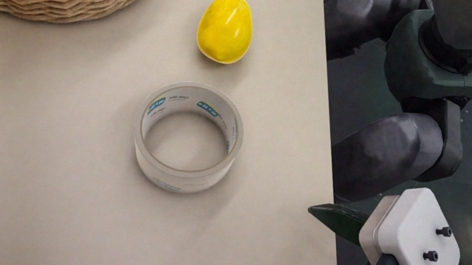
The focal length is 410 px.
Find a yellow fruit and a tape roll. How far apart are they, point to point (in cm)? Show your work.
Yellow fruit: at (222, 40), depth ~ 37.4 cm
Tape roll: at (201, 99), depth ~ 36.1 cm
Difference across the image ~ 5.7 cm
Depth difference = 37.4 - 36.1 = 1.3 cm
Distance = sqrt(difference across the image**2 + depth difference**2) = sqrt(5.7**2 + 1.3**2) = 5.8 cm
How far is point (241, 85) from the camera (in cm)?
41.1
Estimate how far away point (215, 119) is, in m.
0.381
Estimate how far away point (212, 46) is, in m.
0.376
